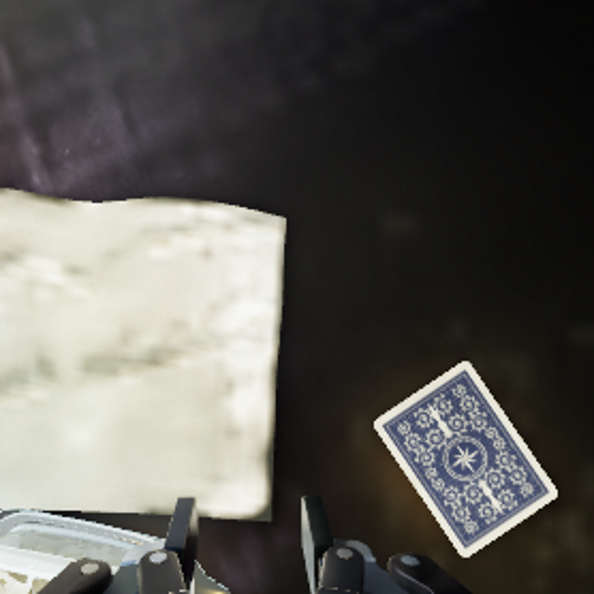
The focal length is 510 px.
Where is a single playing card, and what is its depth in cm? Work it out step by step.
Pixel: (481, 486)
Edges: (419, 391), (511, 527)
Size in pixels = sqrt((511 - 419)^2 + (527 - 391)^2) = 164 px
Actual size ≈ 8.8 cm
Depth = focal length * actual size / size in pixels = 510 * 8.8 / 164 = 27.4 cm
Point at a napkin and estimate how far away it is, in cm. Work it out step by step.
Pixel: (172, 347)
Edges: (117, 512), (131, 198)
Size in pixels = sqrt((131 - 117)^2 + (512 - 198)^2) = 314 px
Actual size ≈ 17.4 cm
Depth = focal length * actual size / size in pixels = 510 * 17.4 / 314 = 28.3 cm
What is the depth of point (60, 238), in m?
0.288
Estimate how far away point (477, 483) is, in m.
0.280
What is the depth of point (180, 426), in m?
0.284
